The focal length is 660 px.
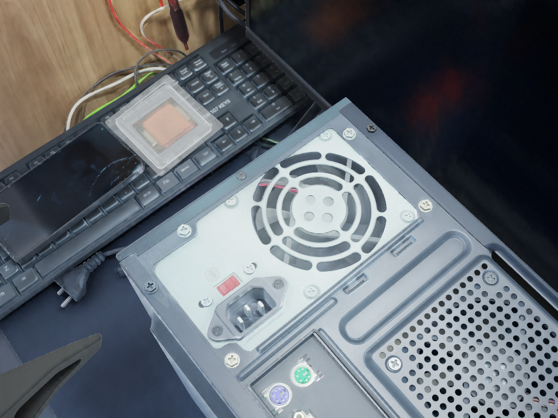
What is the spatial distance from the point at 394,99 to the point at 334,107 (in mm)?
142

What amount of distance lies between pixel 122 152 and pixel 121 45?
13.7 cm

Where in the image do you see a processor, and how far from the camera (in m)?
(152,117), 0.677 m

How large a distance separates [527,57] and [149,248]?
0.249 metres

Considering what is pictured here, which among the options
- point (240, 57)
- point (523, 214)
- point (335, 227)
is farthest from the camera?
point (240, 57)

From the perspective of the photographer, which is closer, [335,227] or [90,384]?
[335,227]

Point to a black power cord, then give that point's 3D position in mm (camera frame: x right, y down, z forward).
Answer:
(78,278), at (-193, 67, 631)

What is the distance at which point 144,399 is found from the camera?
600 mm

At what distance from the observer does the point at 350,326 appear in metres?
0.343

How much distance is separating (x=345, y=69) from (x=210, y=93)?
195 mm

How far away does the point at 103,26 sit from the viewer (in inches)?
26.95

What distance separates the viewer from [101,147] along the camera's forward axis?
66.7 centimetres

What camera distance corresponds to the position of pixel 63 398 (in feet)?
1.967

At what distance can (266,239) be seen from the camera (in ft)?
1.423

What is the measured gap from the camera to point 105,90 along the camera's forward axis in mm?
759

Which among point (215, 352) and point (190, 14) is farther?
point (190, 14)

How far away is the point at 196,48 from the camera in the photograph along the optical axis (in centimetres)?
81.5

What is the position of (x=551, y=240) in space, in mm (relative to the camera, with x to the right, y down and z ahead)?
(198, 23, 475)

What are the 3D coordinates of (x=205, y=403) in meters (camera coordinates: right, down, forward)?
(-0.040, 0.105, 0.355)

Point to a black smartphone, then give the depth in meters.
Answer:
[84,182], 0.652 meters
